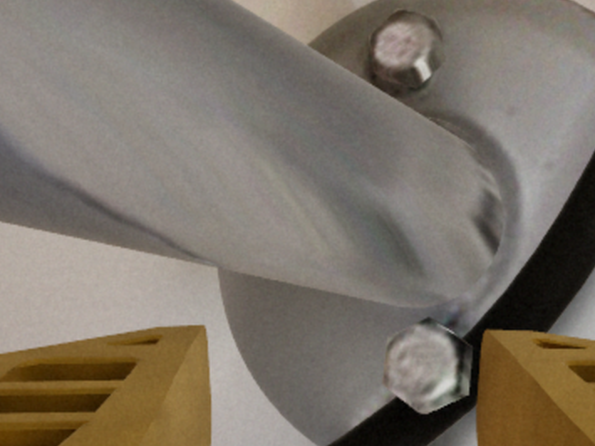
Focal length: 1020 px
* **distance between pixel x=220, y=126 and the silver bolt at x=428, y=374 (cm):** 5.4
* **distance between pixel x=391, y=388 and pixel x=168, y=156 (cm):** 5.7
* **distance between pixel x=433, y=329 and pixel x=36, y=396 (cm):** 5.7
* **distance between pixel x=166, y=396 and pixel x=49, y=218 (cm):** 1.7
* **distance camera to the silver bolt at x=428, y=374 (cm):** 12.4
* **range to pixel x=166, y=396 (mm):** 79
